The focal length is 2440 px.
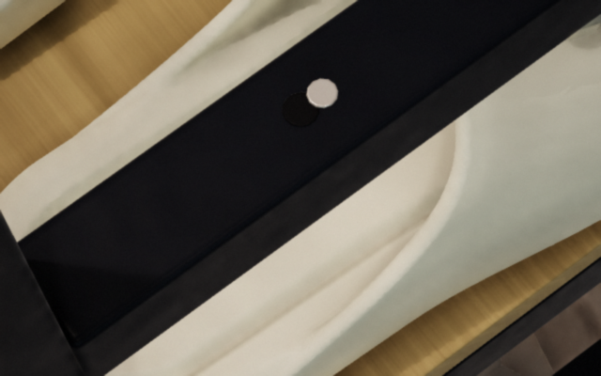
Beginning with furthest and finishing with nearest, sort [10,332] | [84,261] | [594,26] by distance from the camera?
[594,26], [84,261], [10,332]

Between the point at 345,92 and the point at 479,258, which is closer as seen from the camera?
the point at 345,92

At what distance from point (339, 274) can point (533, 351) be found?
34.8cm

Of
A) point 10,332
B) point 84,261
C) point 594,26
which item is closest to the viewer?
point 10,332

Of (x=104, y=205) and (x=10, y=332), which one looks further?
(x=104, y=205)

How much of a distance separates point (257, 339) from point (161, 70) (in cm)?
7.5

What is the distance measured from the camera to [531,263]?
621 mm

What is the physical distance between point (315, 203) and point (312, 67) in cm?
2.6

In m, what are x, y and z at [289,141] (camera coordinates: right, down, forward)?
(-0.002, -0.009, 0.451)

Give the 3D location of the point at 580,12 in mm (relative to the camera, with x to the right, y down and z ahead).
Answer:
(54, -34, 473)

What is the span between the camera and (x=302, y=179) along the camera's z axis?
0.449m

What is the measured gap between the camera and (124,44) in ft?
2.133

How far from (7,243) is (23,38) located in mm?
274

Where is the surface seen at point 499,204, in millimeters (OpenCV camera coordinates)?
(47, 4, 579)

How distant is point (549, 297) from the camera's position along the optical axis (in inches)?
24.85

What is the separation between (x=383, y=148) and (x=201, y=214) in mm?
39

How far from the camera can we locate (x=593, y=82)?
575 millimetres

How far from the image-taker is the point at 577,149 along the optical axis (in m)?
0.580

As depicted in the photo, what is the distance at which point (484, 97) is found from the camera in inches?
18.71

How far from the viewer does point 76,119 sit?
64.3 centimetres

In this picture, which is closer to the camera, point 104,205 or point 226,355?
point 104,205

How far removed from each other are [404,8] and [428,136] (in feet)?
0.091

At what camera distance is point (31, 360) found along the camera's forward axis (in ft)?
1.412
